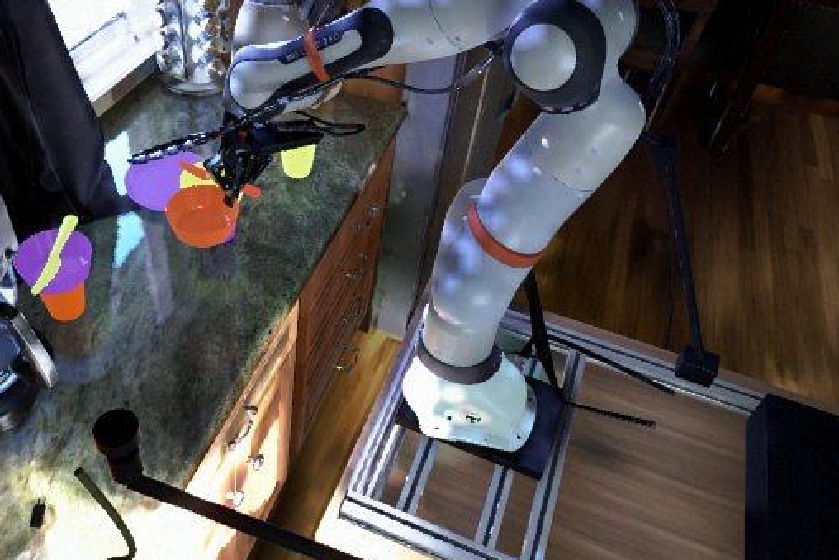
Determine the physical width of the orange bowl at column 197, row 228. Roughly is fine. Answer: about 0.1 m
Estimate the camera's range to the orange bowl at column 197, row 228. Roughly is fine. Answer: about 1.2 m
